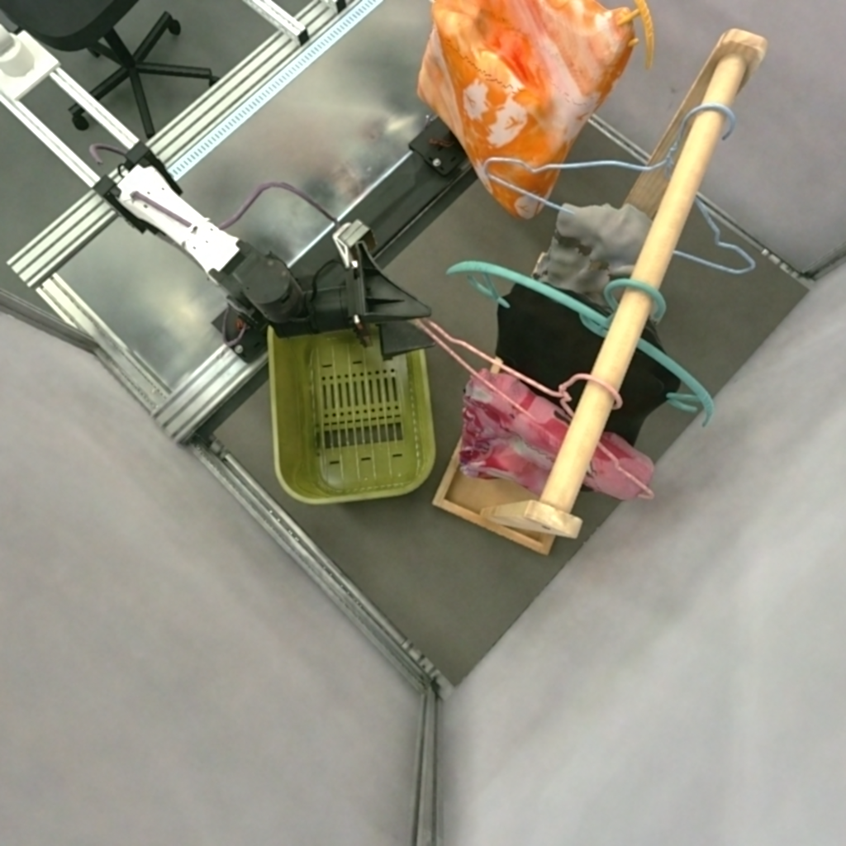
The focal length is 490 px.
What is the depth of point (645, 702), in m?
0.435
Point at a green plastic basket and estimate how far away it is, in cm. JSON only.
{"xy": [302, 405], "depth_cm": 100.5}
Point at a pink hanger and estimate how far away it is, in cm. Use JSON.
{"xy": [568, 398], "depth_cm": 52.6}
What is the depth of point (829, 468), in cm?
48.0
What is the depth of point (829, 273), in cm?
103.7
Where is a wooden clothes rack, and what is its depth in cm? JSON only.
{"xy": [560, 493], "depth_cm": 42.9}
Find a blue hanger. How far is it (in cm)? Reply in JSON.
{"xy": [594, 163], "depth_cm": 60.7}
